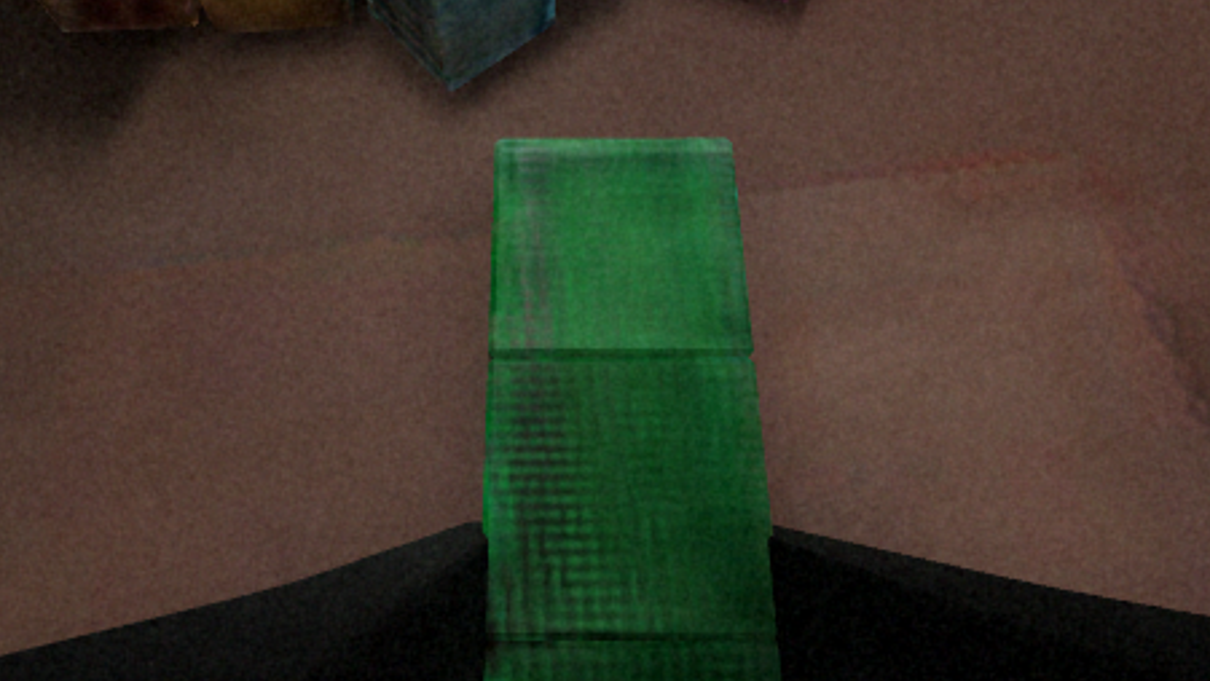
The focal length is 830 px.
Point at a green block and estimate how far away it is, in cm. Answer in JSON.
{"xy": [650, 626], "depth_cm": 5.5}
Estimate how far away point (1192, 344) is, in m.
0.102
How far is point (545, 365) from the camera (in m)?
0.062
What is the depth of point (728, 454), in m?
0.059
